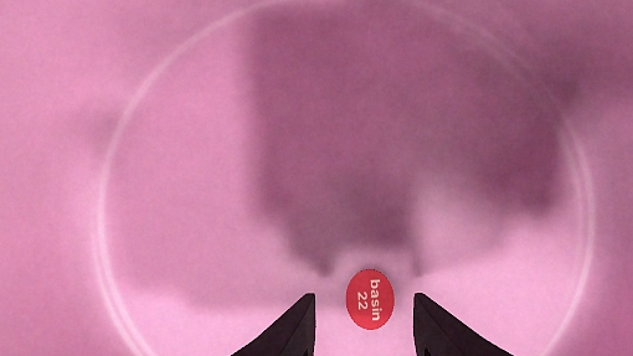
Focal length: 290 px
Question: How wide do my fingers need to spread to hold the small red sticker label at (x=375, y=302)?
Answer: 18 mm

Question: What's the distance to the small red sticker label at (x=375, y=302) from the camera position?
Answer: 107 mm

